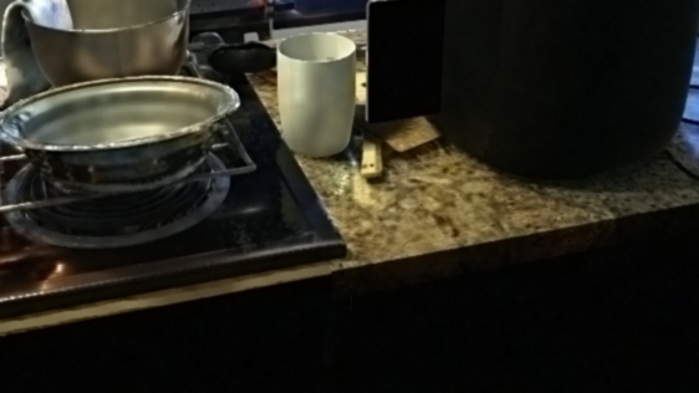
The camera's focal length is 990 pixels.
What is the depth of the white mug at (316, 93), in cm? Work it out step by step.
Physical size ≈ 14.7 cm
Edges: (316, 32), (316, 156)
Apparent size = 156 - 32 = 124 px
Distance = focal length × physical size / apparent size = 990 × 14.7 / 124 = 117.4 cm
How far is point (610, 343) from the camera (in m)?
1.118
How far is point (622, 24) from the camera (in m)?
1.001
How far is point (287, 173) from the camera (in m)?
1.076
